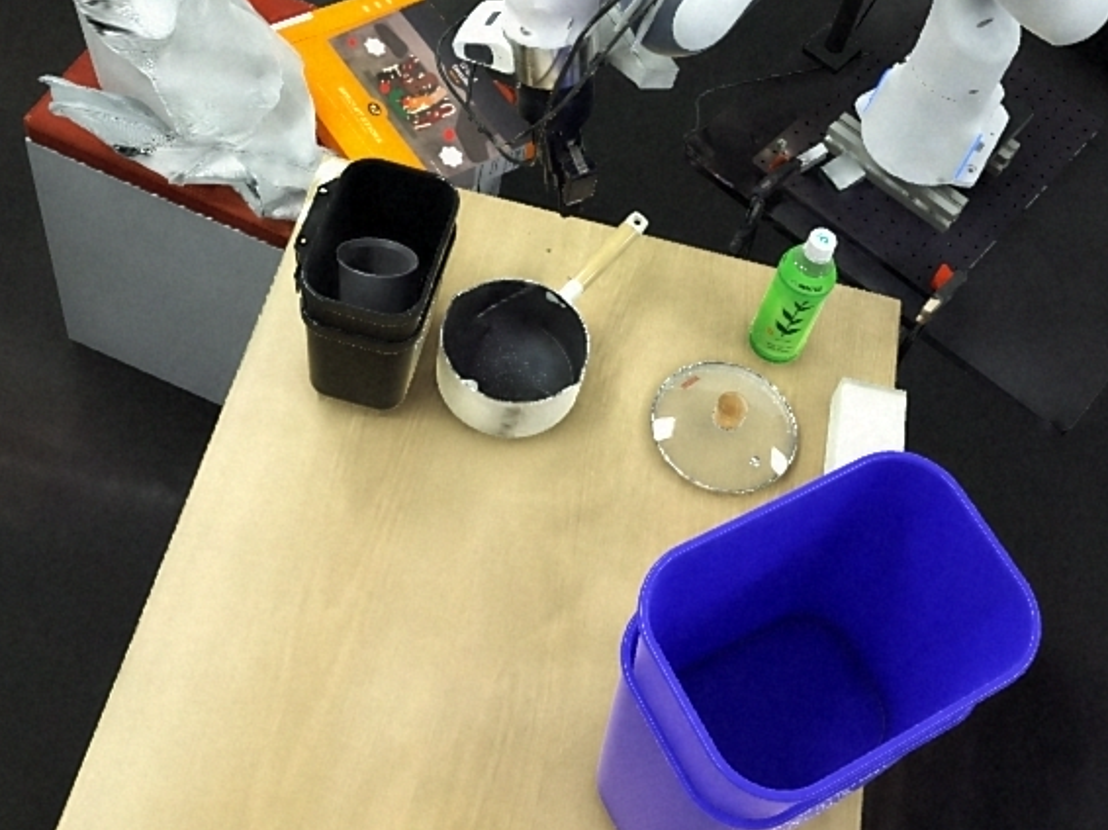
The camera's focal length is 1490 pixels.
The distance from the white saucepan at [513, 347] to the blue recycling bin at [762, 703] is 0.52 m.
The distance from the green bottle at [776, 316] to the white plastic bag at [196, 71] is 0.77 m.
The distance from the glass pan lid at [705, 431] to the black bin at [419, 200] is 0.40 m.
The width of the green bottle at [776, 316] is 0.06 m.
The length of the blue recycling bin at [762, 703] is about 0.30 m.
